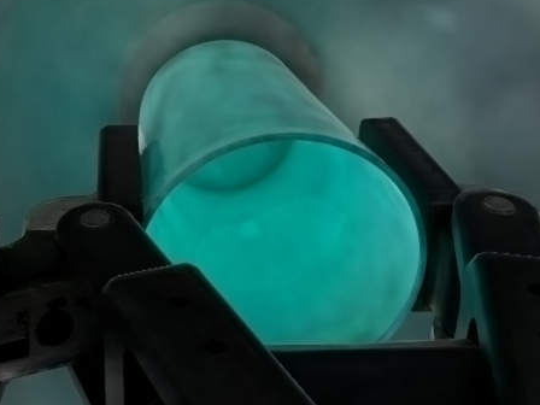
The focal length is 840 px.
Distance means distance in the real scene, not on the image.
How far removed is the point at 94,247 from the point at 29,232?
1.9 centimetres

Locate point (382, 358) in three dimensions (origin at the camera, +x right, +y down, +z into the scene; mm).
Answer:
(12, 18, 102)

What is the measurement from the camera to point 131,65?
19.3 cm

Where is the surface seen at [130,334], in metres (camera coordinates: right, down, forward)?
(-0.016, 0.015, 0.096)

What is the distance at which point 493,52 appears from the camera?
18.4 centimetres

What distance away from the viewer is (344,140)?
133 millimetres

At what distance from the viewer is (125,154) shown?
148 millimetres

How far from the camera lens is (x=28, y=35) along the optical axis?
171 millimetres

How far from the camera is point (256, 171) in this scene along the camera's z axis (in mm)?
206

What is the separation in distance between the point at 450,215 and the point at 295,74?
0.234 ft

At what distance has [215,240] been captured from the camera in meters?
0.19

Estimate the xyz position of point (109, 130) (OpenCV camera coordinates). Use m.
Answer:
(-0.031, -0.014, 0.158)

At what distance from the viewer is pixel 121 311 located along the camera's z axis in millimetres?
98

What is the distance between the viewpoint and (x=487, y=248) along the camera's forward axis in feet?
0.40
